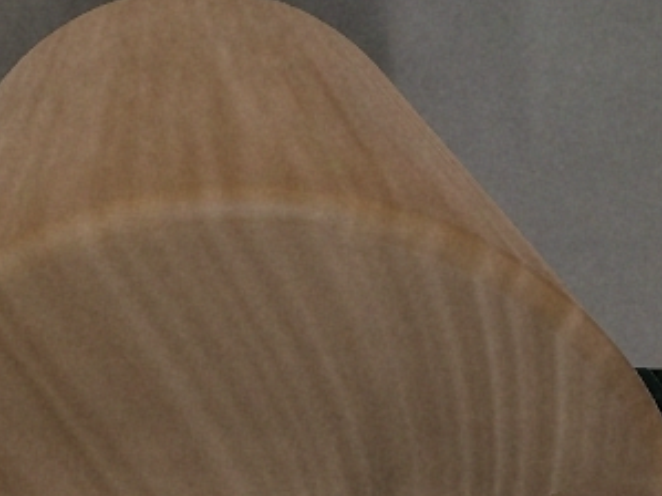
Q1. nearer the camera? the point at (514,74) or the point at (231,246)
A1. The point at (231,246) is the nearer one.

Q2. nearer the camera? the point at (574,362) or the point at (649,34)
A2. The point at (574,362) is the nearer one.

Q3. Report the depth value at the point at (565,377).
A3. 4.6 inches, roughly.

Q4. How far into the scene is the point at (510,441), counting from the camera?
A4. Close to 4.6 inches.

Q5. Quick one: depth of the point at (43,355)?
A5. The camera is 4.3 inches from the point at (43,355).

